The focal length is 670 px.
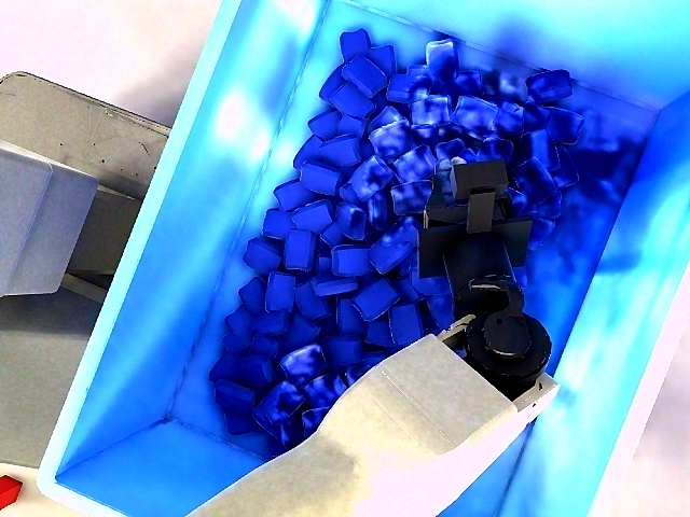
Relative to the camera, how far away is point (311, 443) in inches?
18.08

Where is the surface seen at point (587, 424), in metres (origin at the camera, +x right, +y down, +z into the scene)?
(0.212, 0.146, 0.583)

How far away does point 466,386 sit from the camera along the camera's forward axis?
0.483 metres

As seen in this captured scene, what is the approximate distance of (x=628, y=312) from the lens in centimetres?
59.1

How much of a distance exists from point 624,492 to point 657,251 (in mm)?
791

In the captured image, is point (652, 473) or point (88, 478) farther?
point (652, 473)

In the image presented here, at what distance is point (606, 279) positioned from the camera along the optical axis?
27.16 inches

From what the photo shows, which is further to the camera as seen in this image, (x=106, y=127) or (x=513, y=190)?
(x=106, y=127)

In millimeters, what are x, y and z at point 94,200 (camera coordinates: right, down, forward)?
(-332, -76, 882)

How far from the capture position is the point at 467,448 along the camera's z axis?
0.448 metres

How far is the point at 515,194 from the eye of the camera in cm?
71.7

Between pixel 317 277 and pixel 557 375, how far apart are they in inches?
11.17

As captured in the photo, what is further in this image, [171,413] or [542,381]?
[171,413]

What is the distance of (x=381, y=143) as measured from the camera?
28.49 inches

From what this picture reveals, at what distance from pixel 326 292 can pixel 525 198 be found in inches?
9.37

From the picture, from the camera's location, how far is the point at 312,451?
0.451 meters
